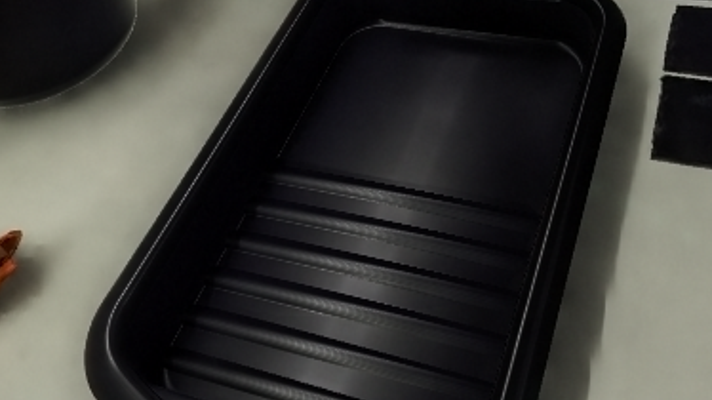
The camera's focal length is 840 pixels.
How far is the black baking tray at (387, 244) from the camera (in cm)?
31.7
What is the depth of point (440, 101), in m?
0.38
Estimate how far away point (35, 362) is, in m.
0.31
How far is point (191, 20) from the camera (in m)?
0.45
